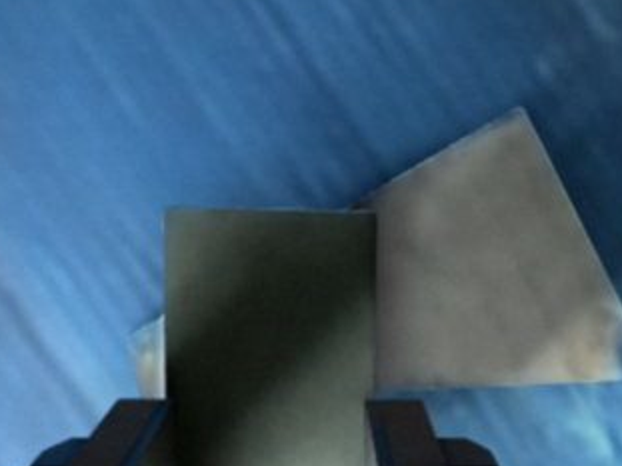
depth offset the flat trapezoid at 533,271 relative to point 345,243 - 27 mm.
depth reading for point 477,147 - 158 mm.
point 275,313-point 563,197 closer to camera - Point 275,313.
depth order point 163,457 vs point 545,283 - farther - Point 545,283.
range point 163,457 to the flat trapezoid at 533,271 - 62 mm.
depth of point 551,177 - 158 mm.
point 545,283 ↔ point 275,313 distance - 46 mm.
